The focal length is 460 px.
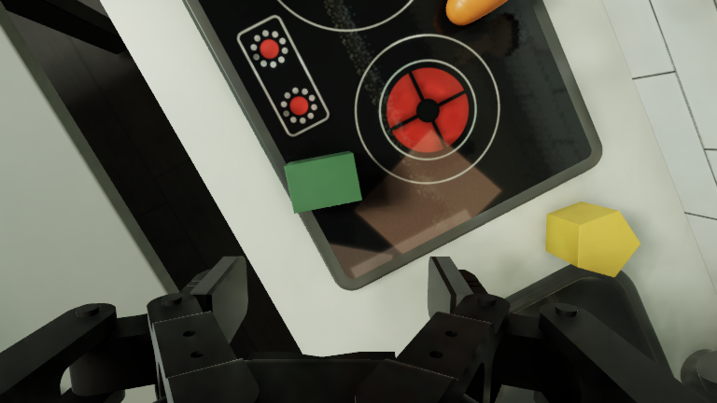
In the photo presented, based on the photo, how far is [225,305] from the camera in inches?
5.45

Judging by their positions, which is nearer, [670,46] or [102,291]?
[670,46]

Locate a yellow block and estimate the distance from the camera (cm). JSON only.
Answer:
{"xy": [588, 248], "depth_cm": 26.3}

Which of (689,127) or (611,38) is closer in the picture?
(689,127)

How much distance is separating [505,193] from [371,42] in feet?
0.414

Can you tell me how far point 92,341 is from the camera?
0.343 feet

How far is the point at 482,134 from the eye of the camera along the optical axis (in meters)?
0.284

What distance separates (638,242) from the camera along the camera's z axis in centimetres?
26.5

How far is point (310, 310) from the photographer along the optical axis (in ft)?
0.970

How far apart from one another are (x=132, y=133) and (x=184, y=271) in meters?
0.264

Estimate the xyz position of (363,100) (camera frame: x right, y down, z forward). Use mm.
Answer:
(3, -61, 276)

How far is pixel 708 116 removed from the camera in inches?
9.84

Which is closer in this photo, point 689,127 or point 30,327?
point 689,127

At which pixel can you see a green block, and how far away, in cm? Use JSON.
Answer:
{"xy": [329, 190], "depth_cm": 24.3}

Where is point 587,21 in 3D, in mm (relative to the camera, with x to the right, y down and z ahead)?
(143, -112, 284)

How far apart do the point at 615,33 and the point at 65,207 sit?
436 mm

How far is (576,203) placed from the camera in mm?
298

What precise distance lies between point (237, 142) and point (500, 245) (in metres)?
0.181

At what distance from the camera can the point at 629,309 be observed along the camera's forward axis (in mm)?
310
